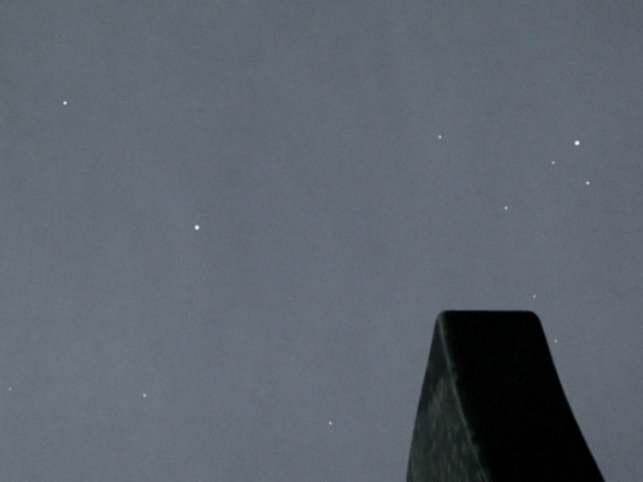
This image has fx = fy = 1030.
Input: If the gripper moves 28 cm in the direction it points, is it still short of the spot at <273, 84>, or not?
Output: no
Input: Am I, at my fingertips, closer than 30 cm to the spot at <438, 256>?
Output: yes
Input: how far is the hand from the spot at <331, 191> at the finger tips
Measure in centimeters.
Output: 24.3
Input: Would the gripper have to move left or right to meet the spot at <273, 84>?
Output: right
